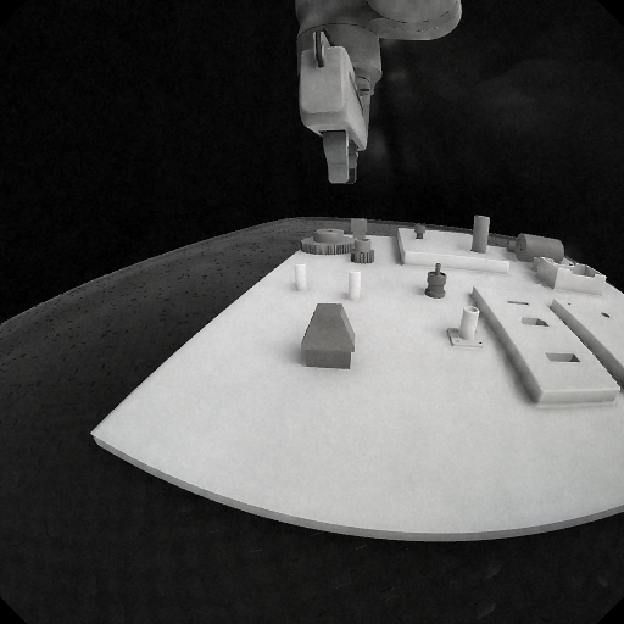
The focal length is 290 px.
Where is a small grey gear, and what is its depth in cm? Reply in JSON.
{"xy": [366, 256], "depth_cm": 26.0}
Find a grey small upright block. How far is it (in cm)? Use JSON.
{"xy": [324, 350], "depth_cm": 11.4}
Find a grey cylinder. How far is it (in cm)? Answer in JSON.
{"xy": [480, 243], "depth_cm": 24.7}
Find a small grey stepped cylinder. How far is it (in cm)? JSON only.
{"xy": [433, 285], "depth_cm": 18.2}
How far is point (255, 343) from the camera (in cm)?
13.9
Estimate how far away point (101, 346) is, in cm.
15.0
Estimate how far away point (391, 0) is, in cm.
13.4
